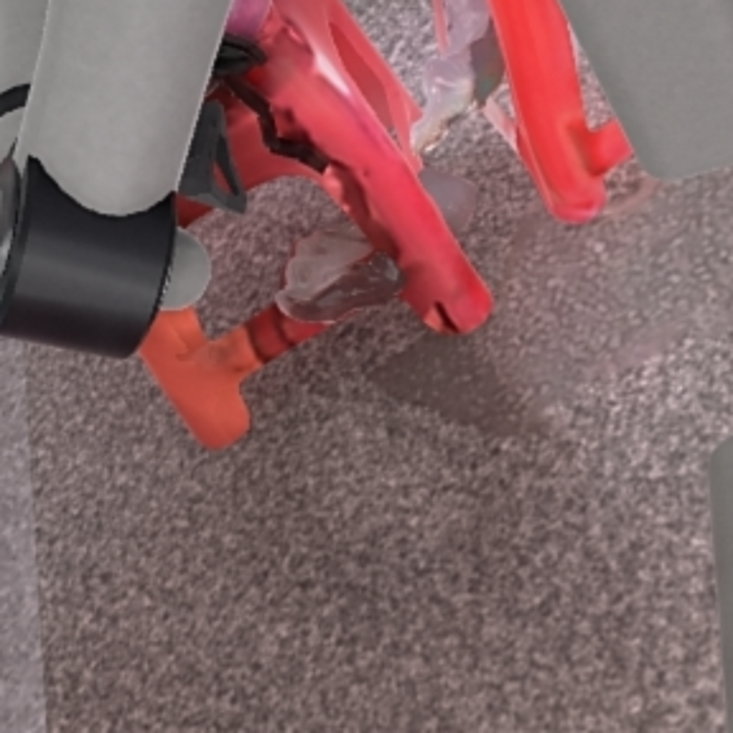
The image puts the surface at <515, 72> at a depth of 216cm.
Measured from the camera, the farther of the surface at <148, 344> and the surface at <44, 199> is the surface at <148, 344>.
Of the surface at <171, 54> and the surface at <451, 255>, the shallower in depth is the surface at <171, 54>.
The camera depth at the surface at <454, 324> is 227cm.
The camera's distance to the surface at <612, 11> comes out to 92cm.
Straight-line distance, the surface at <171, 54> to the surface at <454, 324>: 160cm.
